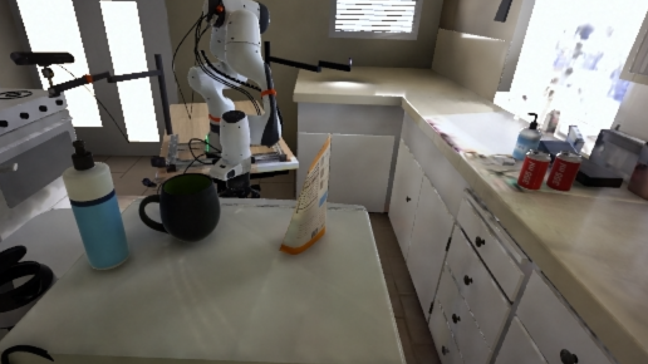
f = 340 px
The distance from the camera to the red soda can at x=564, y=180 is 1087 millimetres.
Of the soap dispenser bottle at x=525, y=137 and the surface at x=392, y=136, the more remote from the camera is the surface at x=392, y=136.
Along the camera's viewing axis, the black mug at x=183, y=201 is 560 millimetres out.
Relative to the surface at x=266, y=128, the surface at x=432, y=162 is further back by 700 millimetres.
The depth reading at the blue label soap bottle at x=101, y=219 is 504 millimetres.
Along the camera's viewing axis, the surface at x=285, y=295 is 525 millimetres out.
